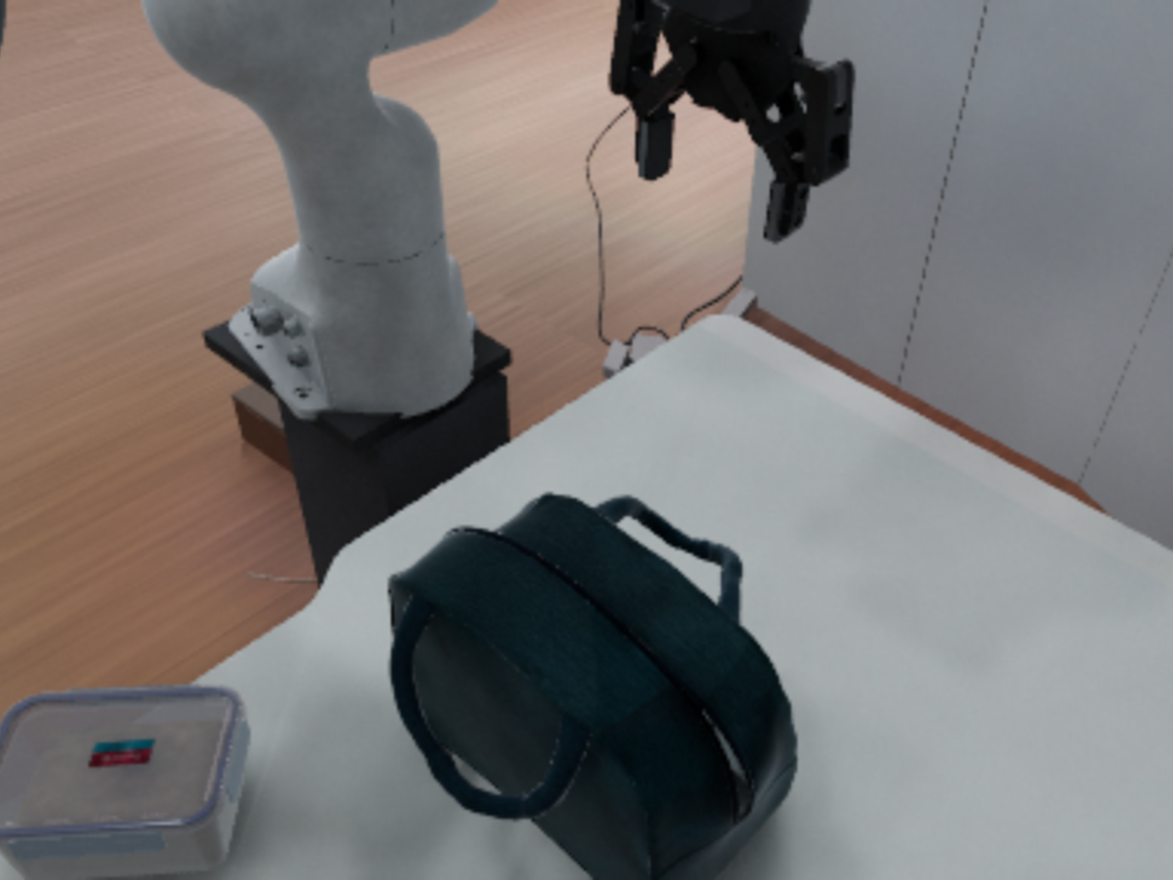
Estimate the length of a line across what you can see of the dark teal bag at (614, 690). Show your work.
Actual size ≈ 18.4 cm
Opposite edges: (425, 756), (756, 641)
Size in pixels = √((756 - 425)² + (756 - 641)²) = 350 px
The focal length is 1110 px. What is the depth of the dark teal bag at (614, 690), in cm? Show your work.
Distance from the camera = focal length × actual size / size in pixels = 1110 × 18.4 / 350 = 58.4 cm
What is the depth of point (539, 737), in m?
0.573
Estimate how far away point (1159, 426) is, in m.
1.818
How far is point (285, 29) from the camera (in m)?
0.678
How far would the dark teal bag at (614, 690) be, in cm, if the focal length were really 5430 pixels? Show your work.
Distance from the camera = focal length × actual size / size in pixels = 5430 × 18.4 / 350 = 285.5 cm
